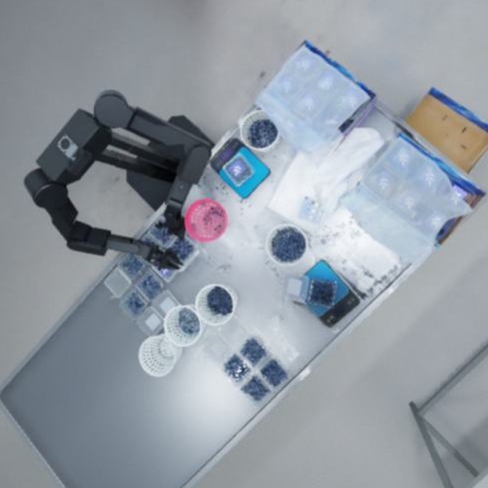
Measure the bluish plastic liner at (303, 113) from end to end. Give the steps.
Actual size ≈ 36.1 cm
Opposite edges: (283, 139), (338, 70)
Size in the image = √((338 − 283)² + (139 − 70)²) = 88 px
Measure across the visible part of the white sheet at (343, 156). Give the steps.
Actual size ≈ 35.2 cm
Opposite edges: (316, 195), (364, 128)
Size in the image = √((364 − 316)² + (195 − 128)²) = 82 px
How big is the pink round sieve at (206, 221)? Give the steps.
Actual size ≈ 19.3 cm
Opposite edges: (206, 198), (206, 241)
Size in the image = 241 − 198 = 43 px
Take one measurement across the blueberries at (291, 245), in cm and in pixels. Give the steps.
Actual size ≈ 14.7 cm
Opposite edges: (271, 245), (304, 245)
Size in the image = 304 − 271 = 33 px
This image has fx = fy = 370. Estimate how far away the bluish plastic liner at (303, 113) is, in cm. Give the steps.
Distance from the camera = focal length × actual size / size in the image = 370 × 36.1 / 88 = 151.8 cm
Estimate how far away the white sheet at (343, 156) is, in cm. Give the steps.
Distance from the camera = focal length × actual size / size in the image = 370 × 35.2 / 82 = 158.8 cm
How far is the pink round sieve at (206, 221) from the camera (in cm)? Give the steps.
Distance from the camera = focal length × actual size / size in the image = 370 × 19.3 / 43 = 166.1 cm
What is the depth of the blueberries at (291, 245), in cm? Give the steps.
Distance from the camera = focal length × actual size / size in the image = 370 × 14.7 / 33 = 164.8 cm
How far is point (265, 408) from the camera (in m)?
1.656
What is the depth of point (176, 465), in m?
1.756
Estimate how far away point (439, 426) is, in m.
2.301
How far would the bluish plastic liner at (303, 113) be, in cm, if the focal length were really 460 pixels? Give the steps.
Distance from the camera = focal length × actual size / size in the image = 460 × 36.1 / 88 = 188.7 cm
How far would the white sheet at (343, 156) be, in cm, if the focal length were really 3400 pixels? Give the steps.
Distance from the camera = focal length × actual size / size in the image = 3400 × 35.2 / 82 = 1459.5 cm
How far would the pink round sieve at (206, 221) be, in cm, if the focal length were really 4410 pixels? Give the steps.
Distance from the camera = focal length × actual size / size in the image = 4410 × 19.3 / 43 = 1979.4 cm
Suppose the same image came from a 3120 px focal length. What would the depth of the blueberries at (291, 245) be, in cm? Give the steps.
Distance from the camera = focal length × actual size / size in the image = 3120 × 14.7 / 33 = 1389.8 cm
